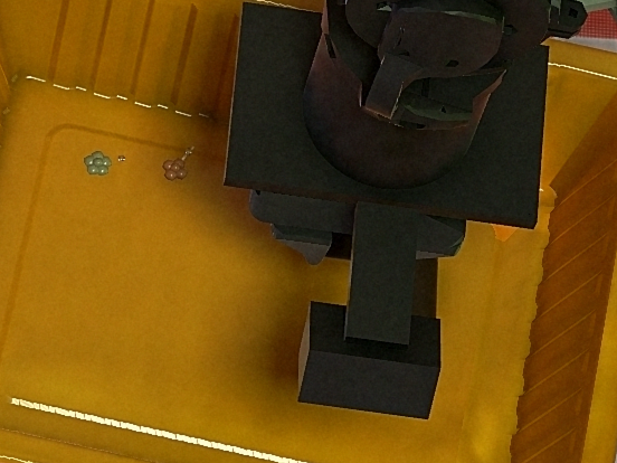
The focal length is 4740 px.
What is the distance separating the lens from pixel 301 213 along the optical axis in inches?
60.89

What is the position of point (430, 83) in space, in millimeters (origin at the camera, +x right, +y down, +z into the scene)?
(38, -46, 1477)

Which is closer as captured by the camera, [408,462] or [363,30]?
[363,30]

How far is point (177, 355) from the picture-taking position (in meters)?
1.672

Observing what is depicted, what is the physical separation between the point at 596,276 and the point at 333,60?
20.7 cm

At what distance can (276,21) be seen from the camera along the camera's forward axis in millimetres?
1554

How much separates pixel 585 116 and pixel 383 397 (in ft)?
0.745

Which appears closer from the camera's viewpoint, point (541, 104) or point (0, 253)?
point (541, 104)

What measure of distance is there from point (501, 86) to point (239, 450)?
0.602 ft

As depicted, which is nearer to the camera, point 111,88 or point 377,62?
point 377,62

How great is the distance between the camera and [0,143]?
1699 mm

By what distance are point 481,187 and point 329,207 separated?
5.0cm

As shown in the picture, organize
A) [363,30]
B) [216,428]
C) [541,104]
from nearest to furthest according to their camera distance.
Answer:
1. [363,30]
2. [541,104]
3. [216,428]

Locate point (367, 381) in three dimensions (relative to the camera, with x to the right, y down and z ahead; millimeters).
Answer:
(19, 47, 1497)

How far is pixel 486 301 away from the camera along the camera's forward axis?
5.568 ft

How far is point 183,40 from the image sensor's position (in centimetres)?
169.2

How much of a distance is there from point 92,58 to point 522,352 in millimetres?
187

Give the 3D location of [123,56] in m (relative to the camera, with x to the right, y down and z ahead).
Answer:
(-0.066, -0.063, 1.701)

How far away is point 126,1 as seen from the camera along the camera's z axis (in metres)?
1.681

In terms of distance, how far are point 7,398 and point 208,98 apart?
0.453ft

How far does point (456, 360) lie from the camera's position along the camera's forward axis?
1685 mm

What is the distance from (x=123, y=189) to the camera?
66.82 inches

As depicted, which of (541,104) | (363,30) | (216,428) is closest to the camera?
(363,30)
